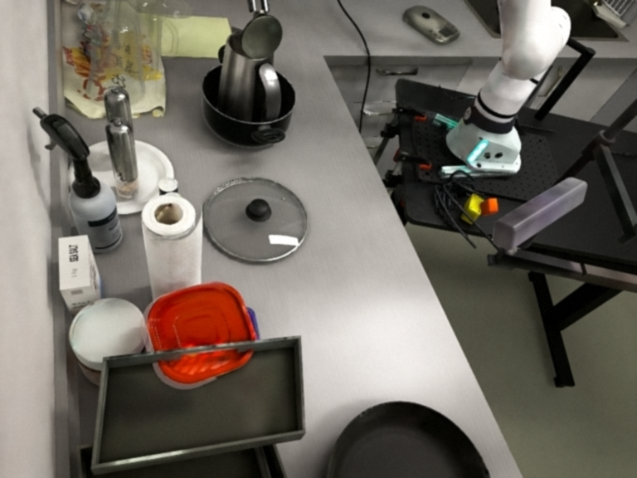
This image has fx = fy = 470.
Work out how long the grey tray near (199, 429) is.
=> Approx. 29.6 centimeters.
In this image, is the grey tray near (199, 429) narrower than 30 centimeters? Reply YES or NO.
=> YES.
Depth comparison between the steel kettle near (258, 41) and the red lidded food container near (174, 383): which is farther?
=> The steel kettle.
